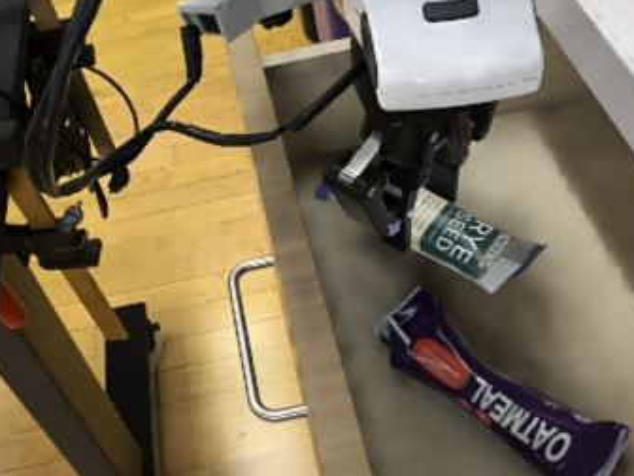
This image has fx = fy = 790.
<question>Give me the direct distance from the point at (240,471) to the purple snack bar at (548,444).</question>
<answer>The Euclidean distance from the point at (240,471) to the purple snack bar at (548,444) measures 32.1 inches.</answer>
<question>Which is farther from the spot the photo was taken from, the rye seed snack bar at (504,255) or the point at (166,238)?</question>
<answer>Comparing the rye seed snack bar at (504,255) with the point at (166,238), the object at greater depth is the point at (166,238).</answer>
<question>How much extra distance from the camera does the purple snack bar at (548,444) have compared with the point at (325,448)?</question>
<answer>The additional distance from the camera to the purple snack bar at (548,444), beyond the point at (325,448), is 3.9 inches.</answer>
<question>At what distance from the camera does the point at (272,346) appear?</question>
<answer>The point at (272,346) has a depth from the camera of 51.3 inches.</answer>
<question>Find the real distance, not the image one, between the rye seed snack bar at (504,255) and the point at (325,448).</question>
<answer>The 3D distance between the rye seed snack bar at (504,255) and the point at (325,448) comes to 8.0 inches.</answer>
